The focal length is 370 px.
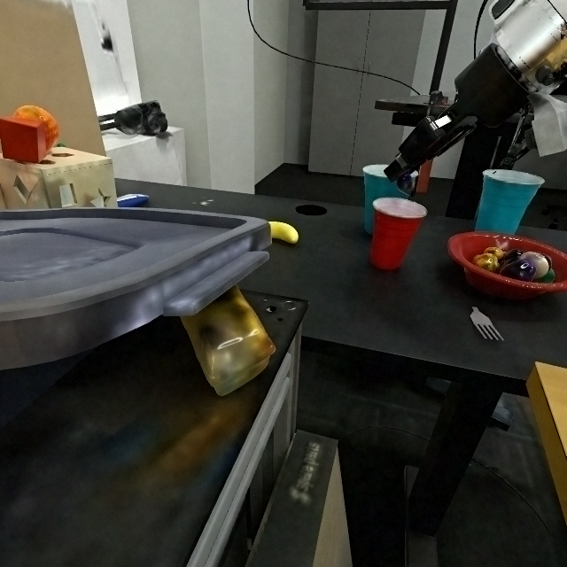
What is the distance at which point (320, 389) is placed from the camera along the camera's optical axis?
1.322m

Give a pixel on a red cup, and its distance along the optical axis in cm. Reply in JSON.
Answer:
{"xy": [386, 251], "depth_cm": 55.4}

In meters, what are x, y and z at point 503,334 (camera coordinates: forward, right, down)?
(0.444, 0.266, 0.062)

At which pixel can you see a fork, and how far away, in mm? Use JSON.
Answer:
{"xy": [477, 318], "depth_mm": 467}

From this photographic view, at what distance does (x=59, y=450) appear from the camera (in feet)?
0.664

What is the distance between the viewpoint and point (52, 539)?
0.537 feet

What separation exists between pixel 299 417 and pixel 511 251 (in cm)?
86.9

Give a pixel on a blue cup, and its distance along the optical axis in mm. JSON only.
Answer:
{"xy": [500, 185], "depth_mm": 623}

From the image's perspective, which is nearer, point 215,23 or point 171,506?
point 171,506

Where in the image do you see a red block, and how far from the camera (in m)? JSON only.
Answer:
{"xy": [22, 136], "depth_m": 0.484}

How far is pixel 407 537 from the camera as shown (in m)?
0.885

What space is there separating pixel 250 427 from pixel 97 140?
94.7 centimetres

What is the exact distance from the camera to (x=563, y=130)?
0.353 m

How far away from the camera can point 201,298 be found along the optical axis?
170 mm

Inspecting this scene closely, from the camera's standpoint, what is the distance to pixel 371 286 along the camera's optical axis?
1.745 feet

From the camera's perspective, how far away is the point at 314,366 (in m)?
1.423

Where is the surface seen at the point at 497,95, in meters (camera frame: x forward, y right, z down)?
(0.387, 0.225, -0.198)

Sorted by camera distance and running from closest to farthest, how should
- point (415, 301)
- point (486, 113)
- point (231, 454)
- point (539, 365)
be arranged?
point (231, 454) < point (539, 365) < point (486, 113) < point (415, 301)

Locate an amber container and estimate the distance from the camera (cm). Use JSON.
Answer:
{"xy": [236, 361], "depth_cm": 23.0}

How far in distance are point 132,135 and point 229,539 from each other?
1.495 metres

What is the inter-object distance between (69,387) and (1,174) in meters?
0.473

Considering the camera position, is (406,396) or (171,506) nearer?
(171,506)
